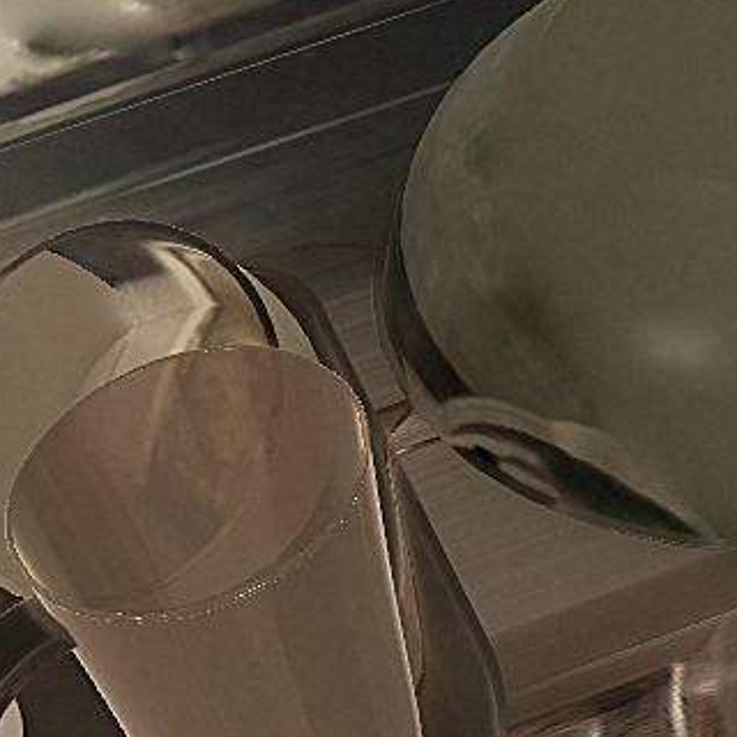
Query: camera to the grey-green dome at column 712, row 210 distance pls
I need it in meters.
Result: around 0.764 m
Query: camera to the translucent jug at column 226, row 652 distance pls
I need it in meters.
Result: around 0.666 m
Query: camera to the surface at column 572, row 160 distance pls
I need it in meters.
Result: around 0.799 m
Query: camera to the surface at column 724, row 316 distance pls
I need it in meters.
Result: around 0.757 m
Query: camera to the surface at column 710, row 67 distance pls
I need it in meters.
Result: around 0.820 m
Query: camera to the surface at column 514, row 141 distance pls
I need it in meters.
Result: around 0.827 m
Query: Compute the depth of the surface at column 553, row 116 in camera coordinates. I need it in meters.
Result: around 0.815 m
